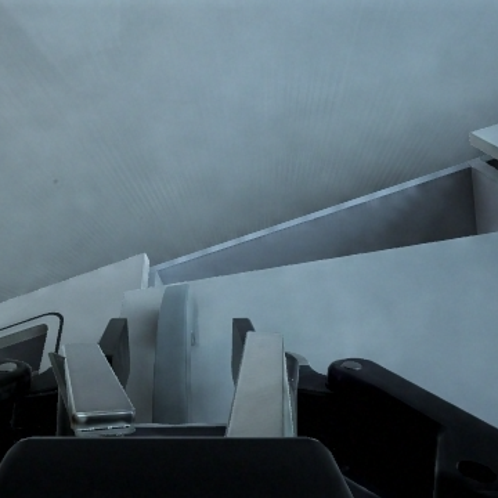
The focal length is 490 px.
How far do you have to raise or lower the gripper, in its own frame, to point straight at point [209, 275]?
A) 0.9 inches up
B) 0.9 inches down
B
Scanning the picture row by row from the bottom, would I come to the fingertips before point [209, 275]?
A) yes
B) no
A
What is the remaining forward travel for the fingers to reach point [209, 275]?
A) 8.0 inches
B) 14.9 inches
A
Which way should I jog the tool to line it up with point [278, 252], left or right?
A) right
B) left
A
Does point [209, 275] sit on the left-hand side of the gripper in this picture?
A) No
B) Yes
A
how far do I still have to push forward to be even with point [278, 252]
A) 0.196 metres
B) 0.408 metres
A
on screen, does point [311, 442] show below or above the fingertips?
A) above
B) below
B
